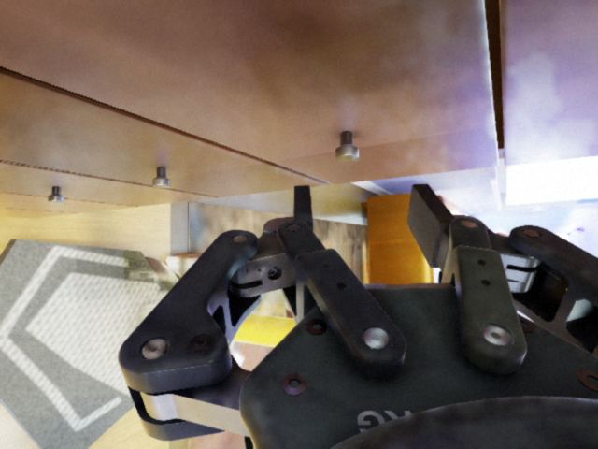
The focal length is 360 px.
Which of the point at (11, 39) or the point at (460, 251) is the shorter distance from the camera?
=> Going with the point at (460, 251).
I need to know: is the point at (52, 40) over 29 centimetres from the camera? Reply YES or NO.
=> NO
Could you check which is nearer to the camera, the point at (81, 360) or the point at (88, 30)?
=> The point at (88, 30), I think.
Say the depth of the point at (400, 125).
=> The point at (400, 125) sits about 22.5 centimetres away.
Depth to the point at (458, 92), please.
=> It's roughly 17.8 centimetres from the lens.
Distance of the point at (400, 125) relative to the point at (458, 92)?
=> About 5.0 centimetres, straight-line.
